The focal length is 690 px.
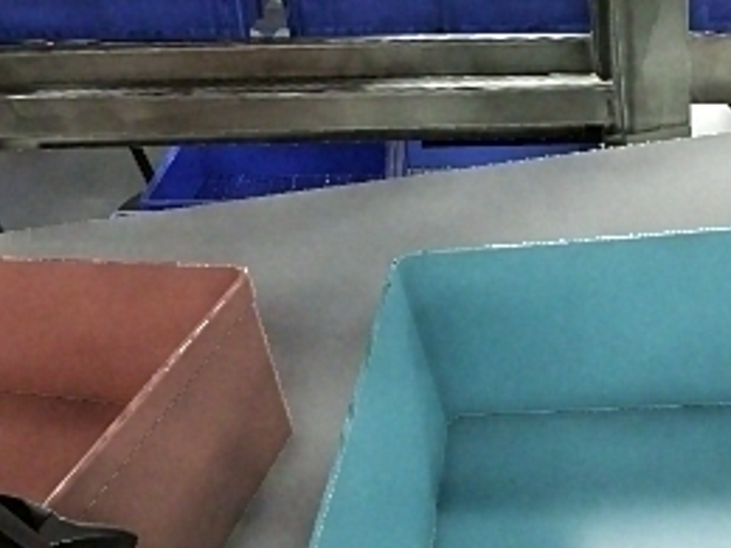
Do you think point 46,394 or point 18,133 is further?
point 18,133

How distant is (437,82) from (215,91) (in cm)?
18.5

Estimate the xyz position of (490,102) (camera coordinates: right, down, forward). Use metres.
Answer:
(0.111, -0.148, 0.584)

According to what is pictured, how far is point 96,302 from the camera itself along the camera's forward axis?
389 mm

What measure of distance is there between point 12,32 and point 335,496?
608mm

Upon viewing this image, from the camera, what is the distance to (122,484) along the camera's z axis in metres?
0.268

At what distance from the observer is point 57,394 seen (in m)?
0.457

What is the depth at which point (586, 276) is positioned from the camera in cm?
29.5

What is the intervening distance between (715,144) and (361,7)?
0.331 m

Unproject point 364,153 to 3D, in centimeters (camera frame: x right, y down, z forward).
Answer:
(1.0, -27.1, 156.5)

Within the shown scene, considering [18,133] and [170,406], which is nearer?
[170,406]

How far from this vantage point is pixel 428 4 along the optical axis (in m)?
0.620

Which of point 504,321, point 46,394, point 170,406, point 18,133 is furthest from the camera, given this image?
point 18,133

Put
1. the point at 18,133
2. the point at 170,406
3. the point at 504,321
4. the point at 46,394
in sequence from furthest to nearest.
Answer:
1. the point at 18,133
2. the point at 46,394
3. the point at 504,321
4. the point at 170,406

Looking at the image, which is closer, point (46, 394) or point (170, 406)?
point (170, 406)

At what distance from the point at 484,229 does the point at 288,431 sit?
216mm

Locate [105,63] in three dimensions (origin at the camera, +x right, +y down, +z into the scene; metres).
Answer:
(-0.211, -0.177, 0.624)

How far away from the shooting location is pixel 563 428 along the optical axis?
1.086ft

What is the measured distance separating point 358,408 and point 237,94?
418 mm

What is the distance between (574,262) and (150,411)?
0.182 meters

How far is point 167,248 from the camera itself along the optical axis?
23.37 inches

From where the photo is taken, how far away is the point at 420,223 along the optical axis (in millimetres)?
531

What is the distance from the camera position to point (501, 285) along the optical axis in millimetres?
308
